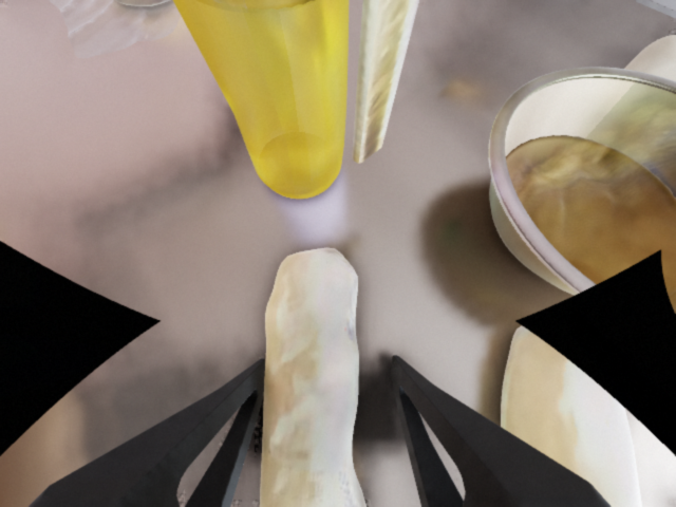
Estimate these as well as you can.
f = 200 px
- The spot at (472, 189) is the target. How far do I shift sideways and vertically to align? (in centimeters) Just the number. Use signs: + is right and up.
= (11.0, 10.0)
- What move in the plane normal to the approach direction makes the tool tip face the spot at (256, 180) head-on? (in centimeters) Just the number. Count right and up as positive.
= (-5.9, 10.7)
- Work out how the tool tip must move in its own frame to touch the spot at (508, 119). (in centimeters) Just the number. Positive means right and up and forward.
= (9.7, 13.3, 2.8)
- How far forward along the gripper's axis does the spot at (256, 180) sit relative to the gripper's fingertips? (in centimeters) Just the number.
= 7.2
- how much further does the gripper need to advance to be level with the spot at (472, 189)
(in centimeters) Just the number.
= 7.0
